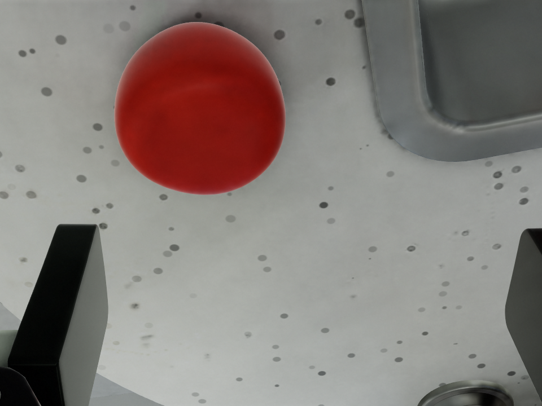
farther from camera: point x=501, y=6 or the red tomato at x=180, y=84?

point x=501, y=6

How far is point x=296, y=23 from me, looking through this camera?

22.1 cm

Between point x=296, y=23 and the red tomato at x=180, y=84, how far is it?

4.8 cm

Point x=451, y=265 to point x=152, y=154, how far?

14.0 cm

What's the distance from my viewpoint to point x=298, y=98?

23.9 cm

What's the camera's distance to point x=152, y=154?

20.3 cm

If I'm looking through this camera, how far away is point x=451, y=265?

29.4 cm

